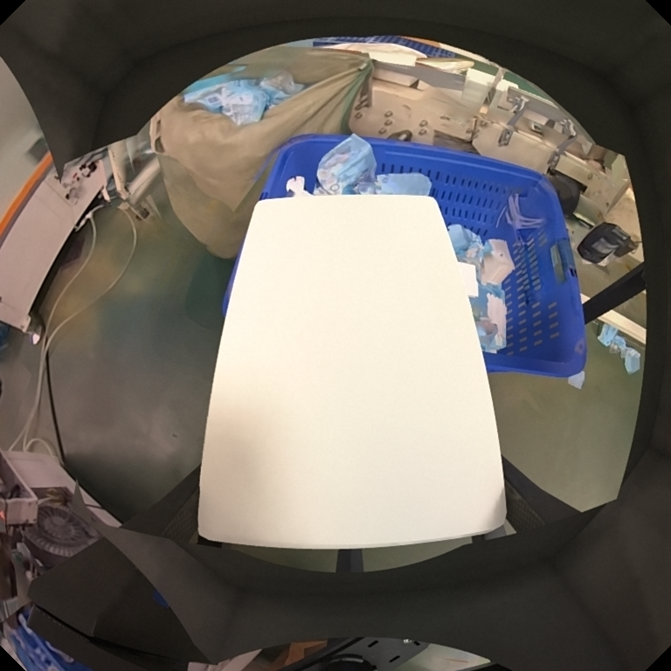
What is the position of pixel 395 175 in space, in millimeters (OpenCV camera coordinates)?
(149, -400, 707)

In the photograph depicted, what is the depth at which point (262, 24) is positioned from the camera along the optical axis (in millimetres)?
10

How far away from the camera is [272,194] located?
60.4cm

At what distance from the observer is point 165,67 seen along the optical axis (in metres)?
0.011

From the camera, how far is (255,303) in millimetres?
104

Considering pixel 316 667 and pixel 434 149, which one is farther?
pixel 434 149

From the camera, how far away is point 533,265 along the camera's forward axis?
66.0 centimetres

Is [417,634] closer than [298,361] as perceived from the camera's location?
Yes

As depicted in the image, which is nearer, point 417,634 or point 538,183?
point 417,634

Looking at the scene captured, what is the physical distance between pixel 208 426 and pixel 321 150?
765 mm

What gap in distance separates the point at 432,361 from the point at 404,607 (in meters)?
0.083

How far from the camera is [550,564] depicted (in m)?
0.012

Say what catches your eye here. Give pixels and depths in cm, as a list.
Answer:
- crumpled wrapper (470, 242): 79.3 cm

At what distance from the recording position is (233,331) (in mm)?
99

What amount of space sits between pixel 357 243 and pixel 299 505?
0.092m

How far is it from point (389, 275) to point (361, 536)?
8.3cm

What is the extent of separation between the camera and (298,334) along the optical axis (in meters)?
0.097

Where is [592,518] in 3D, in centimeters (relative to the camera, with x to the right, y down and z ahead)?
(1.6, 1.1, 1.2)
